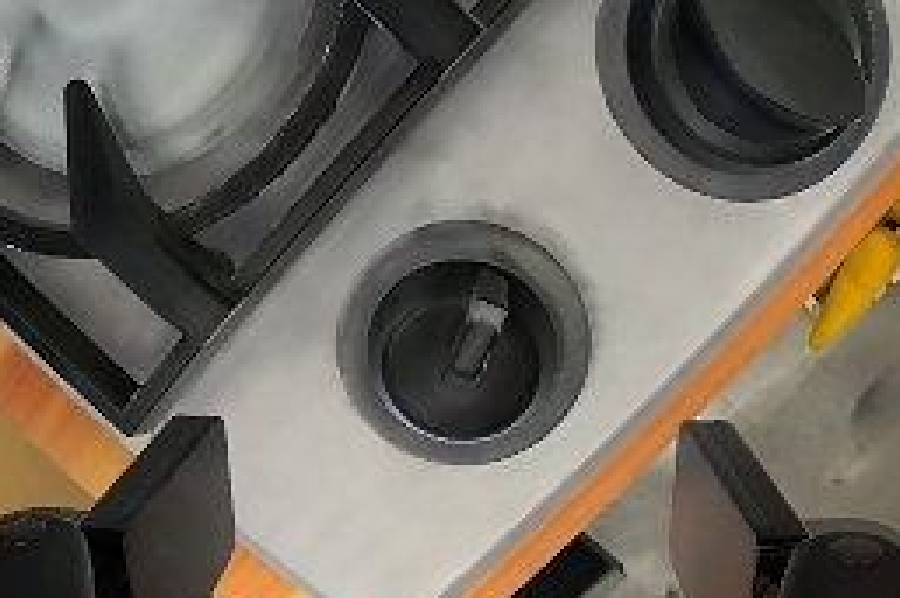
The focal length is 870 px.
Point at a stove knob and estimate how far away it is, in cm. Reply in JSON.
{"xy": [442, 379], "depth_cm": 15.3}
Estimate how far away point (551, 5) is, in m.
0.158
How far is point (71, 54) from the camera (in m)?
0.151
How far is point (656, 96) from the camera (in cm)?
15.0
